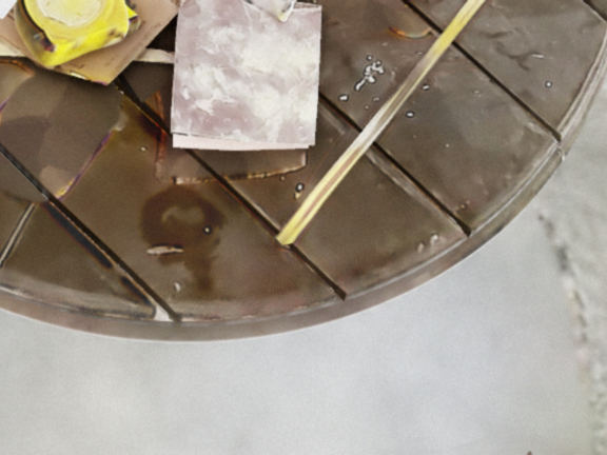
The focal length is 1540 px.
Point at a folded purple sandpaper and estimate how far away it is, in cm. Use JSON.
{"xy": [245, 90], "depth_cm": 116.0}
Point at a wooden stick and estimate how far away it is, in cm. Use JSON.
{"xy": [2, 48], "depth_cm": 117.8}
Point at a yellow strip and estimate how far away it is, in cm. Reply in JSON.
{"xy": [334, 176], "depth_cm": 116.5}
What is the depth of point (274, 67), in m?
1.18
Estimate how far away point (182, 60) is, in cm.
116.3
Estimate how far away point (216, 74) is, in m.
1.16
